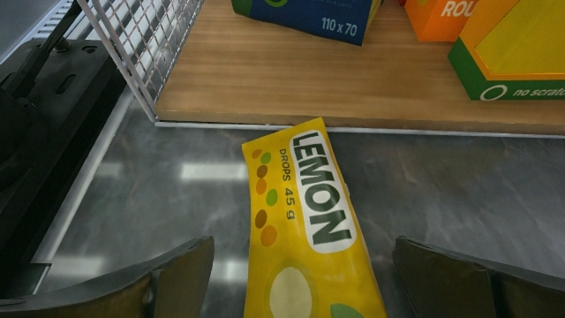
Which is more close to camera, the yellow packet at (323, 230) or the white wire shelf rack at (216, 67)? Use a full sentence. Checking the yellow packet at (323, 230) against the white wire shelf rack at (216, 67), the one with less depth is the yellow packet.
Can you measure the yellow packet at (323, 230) to the white wire shelf rack at (216, 67)? Use a full sentence. Between the yellow packet at (323, 230) and the white wire shelf rack at (216, 67), the distance is 14.4 cm.
What's the range from the camera to point (53, 152)? Use a full sentence. From where the picture was taken, point (53, 152) is about 14.1 cm away.
distance camera point (412, 188)
Tell me briefly. The distance between the lens and point (412, 188) is 15.0 cm.
If I'm looking through this camera, how far away is point (50, 252)? Tell me briefly. Point (50, 252) has a depth from the camera of 13.3 cm.
For this image, determine the depth of point (361, 101). Tell me briefly. The distance between the lens and point (361, 101) is 17.0 cm.
Please tell me the depth of point (403, 230) as seen from the camera. Use a full sentence. From the viewpoint of this photo, point (403, 230) is 13.7 cm away.
please estimate depth for point (312, 162)
Use a full sentence. Relative to the camera, point (312, 162) sits at a depth of 12.5 cm.
